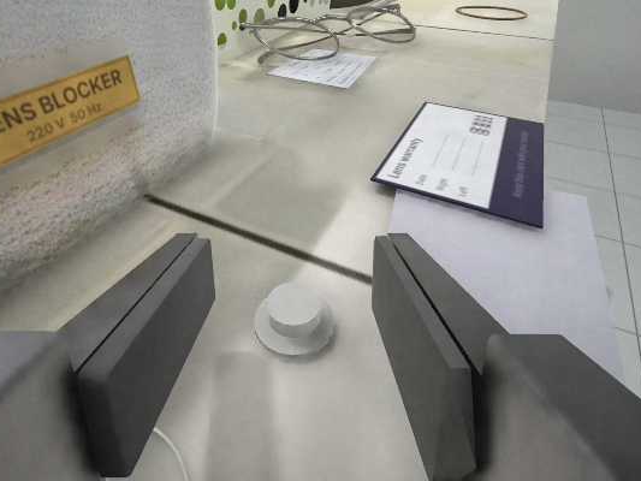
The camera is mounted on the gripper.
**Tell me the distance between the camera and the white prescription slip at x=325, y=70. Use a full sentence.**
Along the camera's viewing axis, the white prescription slip at x=325, y=70 is 9.3 inches out.

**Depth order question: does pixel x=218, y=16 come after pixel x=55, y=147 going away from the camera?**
yes

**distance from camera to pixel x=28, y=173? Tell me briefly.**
Pixel x=28, y=173 appears at a camera distance of 3.4 inches.

